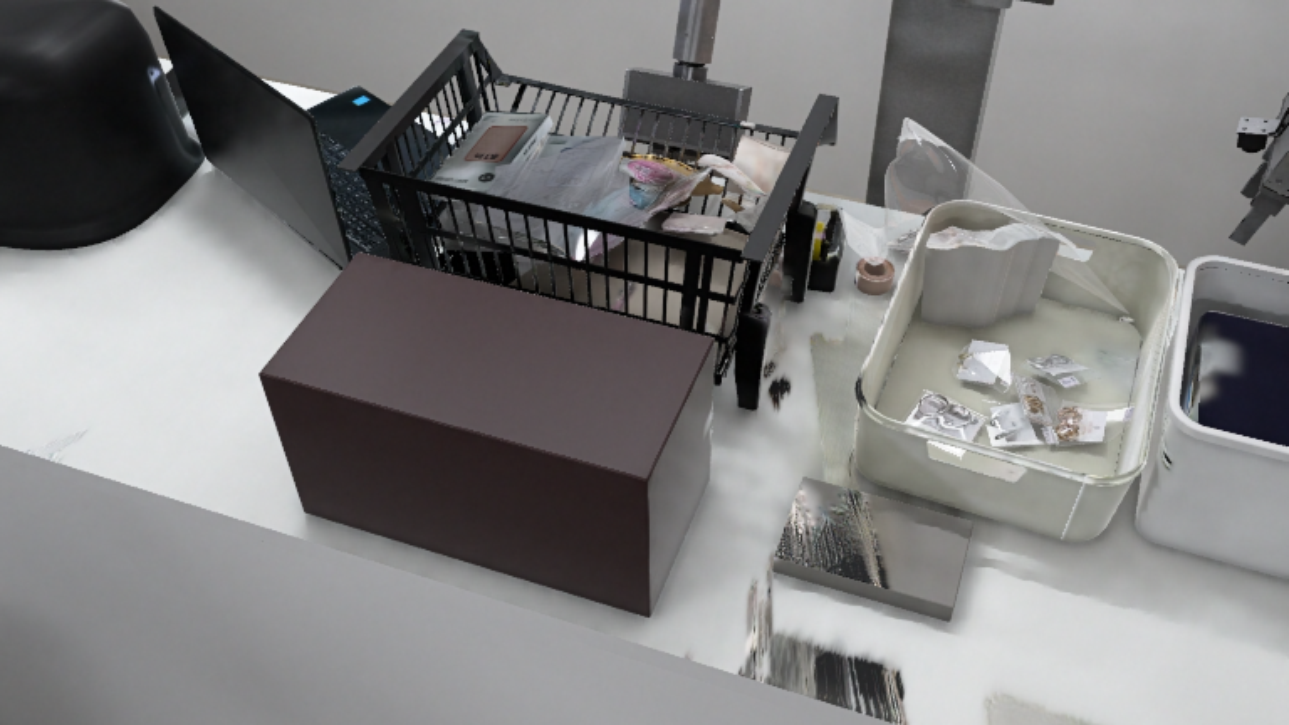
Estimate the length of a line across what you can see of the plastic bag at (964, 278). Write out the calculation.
Real size ≈ 16.8 cm
Endpoints: (928, 323), (1024, 206)
Apparent size = √((1024 - 928)² + (323 - 206)²) = 151 px
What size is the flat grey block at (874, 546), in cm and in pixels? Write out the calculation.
Real size ≈ 17.2 cm
Endpoints: (786, 521), (962, 572)
Apparent size = √((962 - 786)² + (572 - 521)²) = 183 px
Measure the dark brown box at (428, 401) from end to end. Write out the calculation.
Real size ≈ 42.5 cm
Endpoints: (273, 354), (706, 485)
Apparent size = √((706 - 273)² + (485 - 354)²) = 452 px
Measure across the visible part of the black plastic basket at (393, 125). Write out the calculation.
Real size ≈ 48.6 cm
Endpoints: (406, 90), (810, 261)
Apparent size = √((810 - 406)² + (261 - 90)²) = 439 px
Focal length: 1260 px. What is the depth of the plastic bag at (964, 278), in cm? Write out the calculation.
Distance = focal length · real size / apparent size = 1260 · 16.8 / 151 = 140.2 cm
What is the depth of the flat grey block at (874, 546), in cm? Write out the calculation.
Distance = focal length · real size / apparent size = 1260 · 17.2 / 183 = 118.4 cm
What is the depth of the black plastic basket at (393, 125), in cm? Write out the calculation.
Distance = focal length · real size / apparent size = 1260 · 48.6 / 439 = 139.5 cm
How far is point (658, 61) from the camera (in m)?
3.389
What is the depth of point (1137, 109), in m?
3.002
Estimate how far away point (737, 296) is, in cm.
121.1
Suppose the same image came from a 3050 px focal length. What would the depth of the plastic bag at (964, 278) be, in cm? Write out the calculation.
Distance = focal length · real size / apparent size = 3050 · 16.8 / 151 = 339.3 cm
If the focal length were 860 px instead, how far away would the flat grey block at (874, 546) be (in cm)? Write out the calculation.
Distance = focal length · real size / apparent size = 860 · 17.2 / 183 = 80.8 cm
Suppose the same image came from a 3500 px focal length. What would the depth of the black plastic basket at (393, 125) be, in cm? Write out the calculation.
Distance = focal length · real size / apparent size = 3500 · 48.6 / 439 = 387.5 cm
